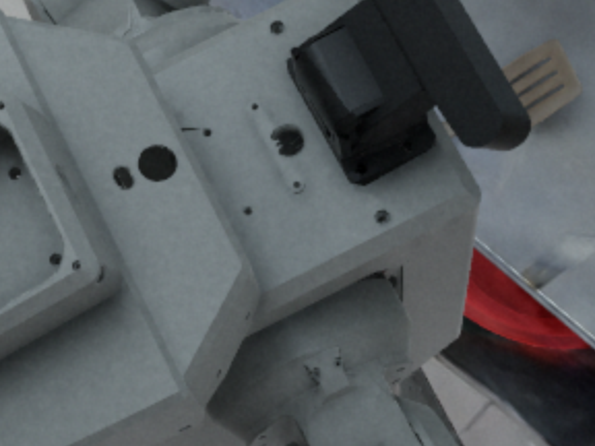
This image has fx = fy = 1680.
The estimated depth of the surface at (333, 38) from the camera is 40.2 inches.
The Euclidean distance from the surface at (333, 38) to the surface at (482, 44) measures 3.5 inches.
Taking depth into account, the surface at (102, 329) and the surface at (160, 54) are 10.1 inches apart.
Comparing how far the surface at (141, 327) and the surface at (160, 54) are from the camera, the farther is the surface at (160, 54).
